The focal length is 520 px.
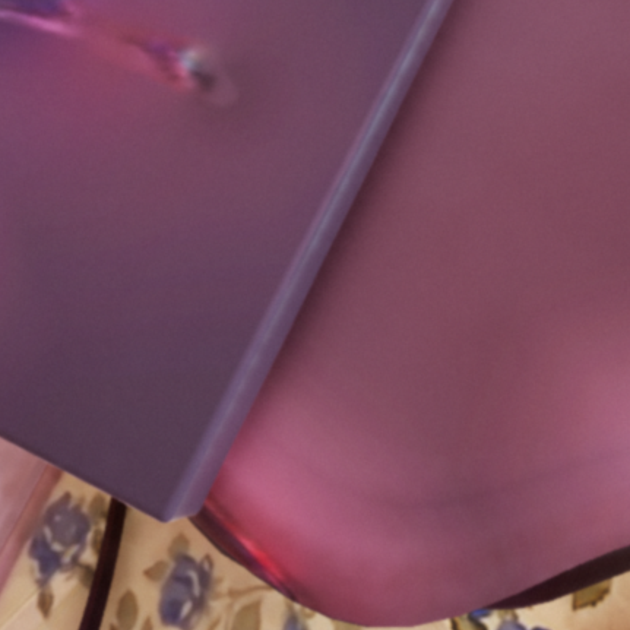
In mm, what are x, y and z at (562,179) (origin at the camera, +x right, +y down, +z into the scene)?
(52, -28, 101)

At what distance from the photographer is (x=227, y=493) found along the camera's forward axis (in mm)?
91

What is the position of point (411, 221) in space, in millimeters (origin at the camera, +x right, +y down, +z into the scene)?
(20, -19, 103)

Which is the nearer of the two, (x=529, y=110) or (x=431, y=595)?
(x=431, y=595)

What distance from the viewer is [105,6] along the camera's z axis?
10.6 cm

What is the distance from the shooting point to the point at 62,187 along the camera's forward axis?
9.6 cm

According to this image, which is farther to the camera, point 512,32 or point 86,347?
point 512,32

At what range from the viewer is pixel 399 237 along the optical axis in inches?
4.03

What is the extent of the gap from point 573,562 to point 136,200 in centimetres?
9.6

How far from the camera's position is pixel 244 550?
0.092 meters

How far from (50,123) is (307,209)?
0.052m

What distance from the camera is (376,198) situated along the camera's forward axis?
4.13 inches

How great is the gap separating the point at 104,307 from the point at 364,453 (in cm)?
5.0

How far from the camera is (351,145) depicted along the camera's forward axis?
0.088 meters

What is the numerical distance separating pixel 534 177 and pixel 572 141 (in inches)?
0.50

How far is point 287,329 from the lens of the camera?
0.093 meters
